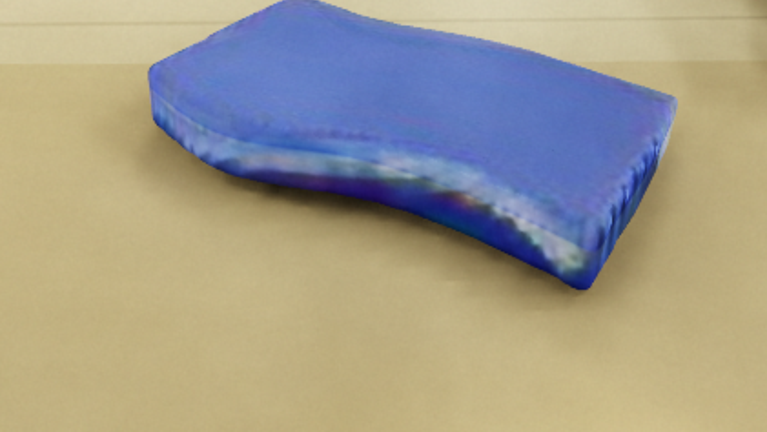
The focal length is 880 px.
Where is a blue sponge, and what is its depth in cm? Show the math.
Pixel: (492, 117)
Edges: (186, 47), (642, 198)
Size in pixels = √((642 − 186)² + (198 − 47)²) = 480 px
Physical size ≈ 11.5 cm
Distance from the camera = focal length × physical size ÷ size in pixels = 880 × 11.5 ÷ 480 = 21.1 cm
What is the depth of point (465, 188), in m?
0.180
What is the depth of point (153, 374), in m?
0.153
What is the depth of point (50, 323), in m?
0.162
